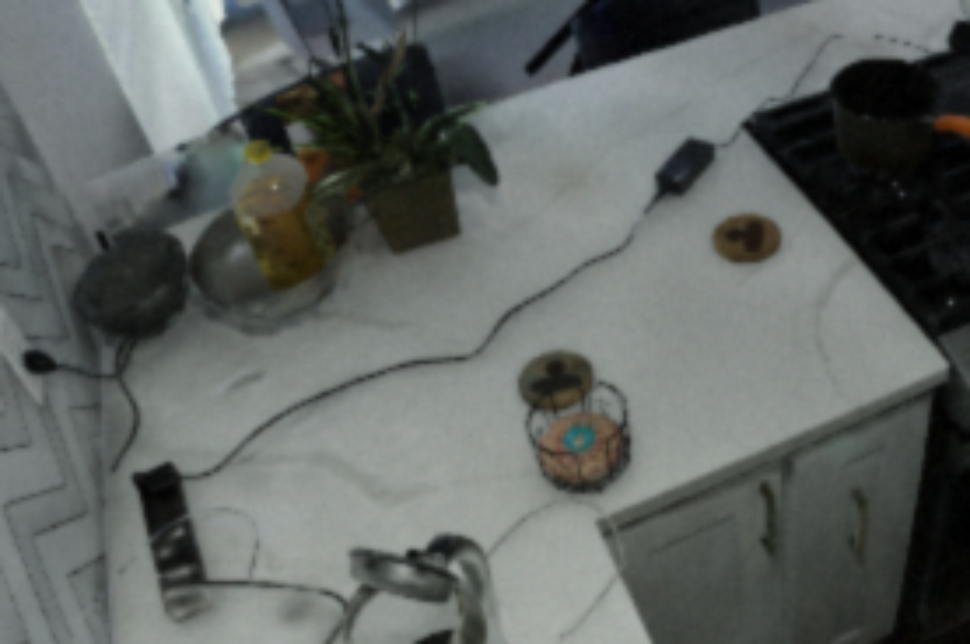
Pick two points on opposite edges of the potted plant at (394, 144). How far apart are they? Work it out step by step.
Actual span ≈ 29.8 cm
Opposite edges: (301, 70), (455, 193)
Span in pixels = √((455 - 301)² + (193 - 70)²) = 197 px
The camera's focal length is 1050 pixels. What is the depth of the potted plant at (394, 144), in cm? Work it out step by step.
Distance = focal length · actual span / span in pixels = 1050 · 29.8 / 197 = 158.8 cm
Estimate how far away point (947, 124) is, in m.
1.378
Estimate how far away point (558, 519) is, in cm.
124.1
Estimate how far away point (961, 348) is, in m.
1.298
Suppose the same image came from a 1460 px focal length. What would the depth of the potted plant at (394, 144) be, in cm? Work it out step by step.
Distance = focal length · actual span / span in pixels = 1460 · 29.8 / 197 = 220.9 cm
